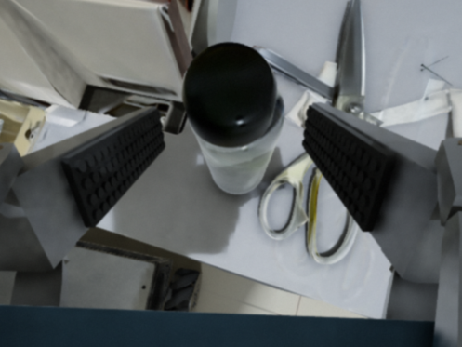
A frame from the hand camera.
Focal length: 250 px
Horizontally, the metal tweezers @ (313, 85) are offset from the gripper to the right.
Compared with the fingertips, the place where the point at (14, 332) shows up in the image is lower.
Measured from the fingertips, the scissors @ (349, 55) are 0.16 m away.
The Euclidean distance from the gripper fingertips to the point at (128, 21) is 0.08 m.
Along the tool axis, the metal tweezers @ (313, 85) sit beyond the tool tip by 0.11 m.
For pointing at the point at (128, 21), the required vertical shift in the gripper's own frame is up.
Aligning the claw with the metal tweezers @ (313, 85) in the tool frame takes 0.07 m to the right and 0.01 m up.
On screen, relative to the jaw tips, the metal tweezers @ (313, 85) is higher.
